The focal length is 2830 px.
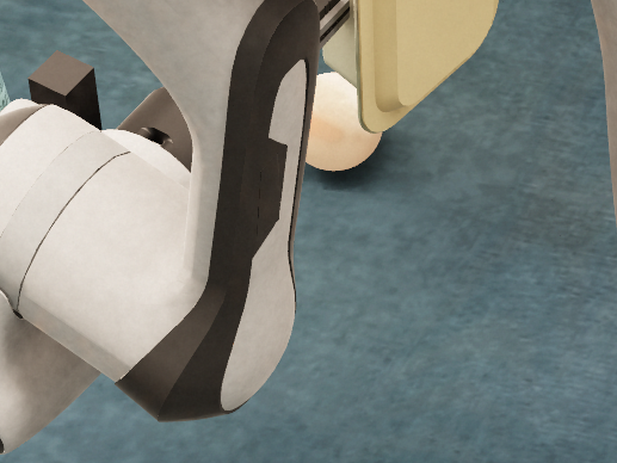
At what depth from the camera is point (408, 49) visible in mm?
1597

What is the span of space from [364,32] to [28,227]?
0.316m

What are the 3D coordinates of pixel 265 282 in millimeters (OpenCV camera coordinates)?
(-20, 23, 1303)

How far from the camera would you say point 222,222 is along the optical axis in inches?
49.47

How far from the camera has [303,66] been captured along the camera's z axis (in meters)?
1.233

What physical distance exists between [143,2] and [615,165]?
0.705 ft

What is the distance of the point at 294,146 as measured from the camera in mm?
1261

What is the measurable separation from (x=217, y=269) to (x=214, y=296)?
0.017m

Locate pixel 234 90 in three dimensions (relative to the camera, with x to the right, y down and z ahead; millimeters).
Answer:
(-31, -60, 1205)

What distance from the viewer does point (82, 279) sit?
131.6 cm

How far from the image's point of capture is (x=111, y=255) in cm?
131.3

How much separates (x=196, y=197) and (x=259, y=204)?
2.8 centimetres

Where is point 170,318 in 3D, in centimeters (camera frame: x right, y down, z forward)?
(-6.4, 4.0, 130.3)

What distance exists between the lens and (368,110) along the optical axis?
161.5cm

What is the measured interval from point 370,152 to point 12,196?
0.546m

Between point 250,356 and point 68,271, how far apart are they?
0.093 metres

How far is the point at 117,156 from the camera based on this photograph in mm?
1344

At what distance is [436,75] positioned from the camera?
163.7 cm
